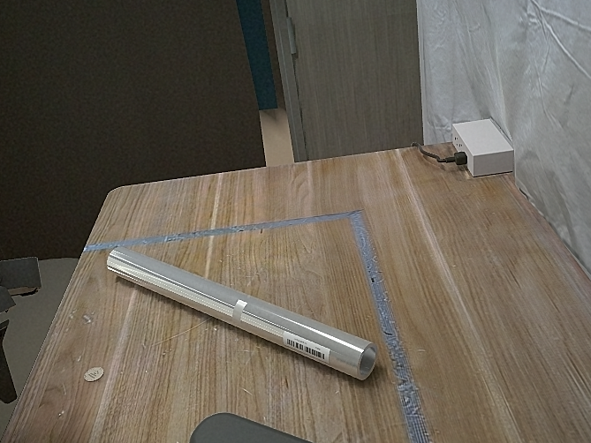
What's the distance from my viewpoint to the surface at [223, 328]? A rough figure will do.
roughly 34in
Which one is more distant from the lens: the surface at [130, 44] or the white power socket box located at [479, 160]?
the surface at [130, 44]
Quick one: depth of the surface at [267, 209]? A rough figure will do.
roughly 44in
In this picture, how far from the camera is the surface at [323, 168]? A rough figure will do.
roughly 49in
